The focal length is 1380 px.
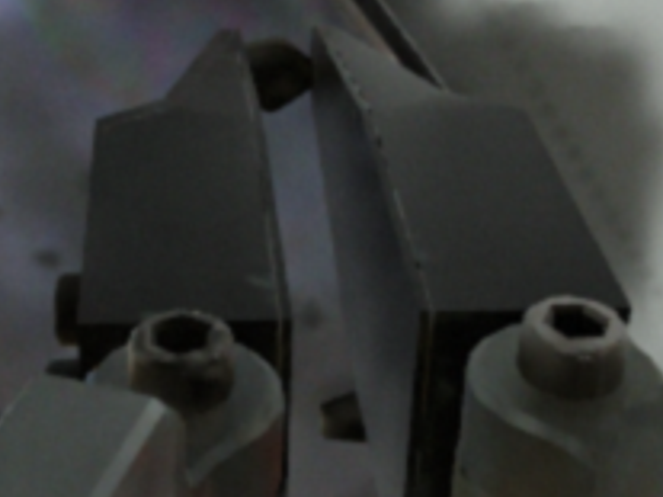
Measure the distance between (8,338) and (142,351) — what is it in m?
0.102

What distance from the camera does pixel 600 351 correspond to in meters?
0.068

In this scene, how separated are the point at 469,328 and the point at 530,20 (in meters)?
0.081

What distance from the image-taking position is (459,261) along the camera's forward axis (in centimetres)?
8.2

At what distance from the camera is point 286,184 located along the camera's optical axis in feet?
0.513

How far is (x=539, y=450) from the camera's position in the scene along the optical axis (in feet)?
0.222

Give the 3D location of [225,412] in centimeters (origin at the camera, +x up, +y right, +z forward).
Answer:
(-0.8, -0.5, 6.7)

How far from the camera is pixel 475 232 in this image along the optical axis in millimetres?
85

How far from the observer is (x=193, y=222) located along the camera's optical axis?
8.5cm

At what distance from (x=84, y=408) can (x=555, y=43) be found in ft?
0.356

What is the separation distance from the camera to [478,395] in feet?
0.228

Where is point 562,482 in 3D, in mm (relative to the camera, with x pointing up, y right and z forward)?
(-11, 11, 67)

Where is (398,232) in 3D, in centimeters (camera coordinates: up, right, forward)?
(0.1, 0.4, 8.5)

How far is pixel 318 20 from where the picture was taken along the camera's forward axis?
0.481 feet

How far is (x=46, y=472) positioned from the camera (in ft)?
0.170
